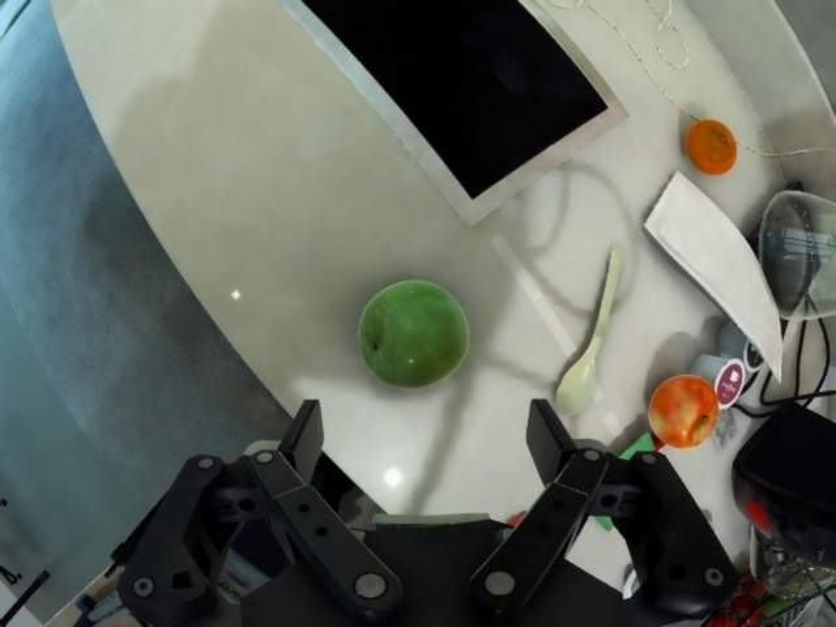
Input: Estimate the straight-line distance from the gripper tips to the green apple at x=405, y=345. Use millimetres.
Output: ~57 mm.
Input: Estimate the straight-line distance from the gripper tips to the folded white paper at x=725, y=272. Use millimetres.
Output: ~301 mm.
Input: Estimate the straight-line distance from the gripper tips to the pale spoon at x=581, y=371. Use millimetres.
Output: ~188 mm.
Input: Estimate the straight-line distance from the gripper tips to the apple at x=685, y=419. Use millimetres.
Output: ~240 mm.
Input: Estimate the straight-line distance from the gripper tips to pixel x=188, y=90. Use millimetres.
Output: ~315 mm.
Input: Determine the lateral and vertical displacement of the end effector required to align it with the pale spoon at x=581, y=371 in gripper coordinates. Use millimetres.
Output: Right 134 mm, down 45 mm.
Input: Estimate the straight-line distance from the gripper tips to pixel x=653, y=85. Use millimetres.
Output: ~351 mm.
